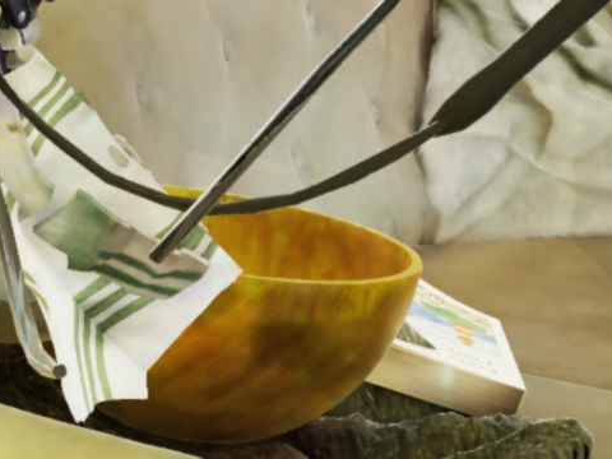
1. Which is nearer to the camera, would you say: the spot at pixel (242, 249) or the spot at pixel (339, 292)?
spot at pixel (339, 292)
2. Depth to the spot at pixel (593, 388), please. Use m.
1.8
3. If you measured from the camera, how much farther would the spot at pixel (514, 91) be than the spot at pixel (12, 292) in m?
1.4
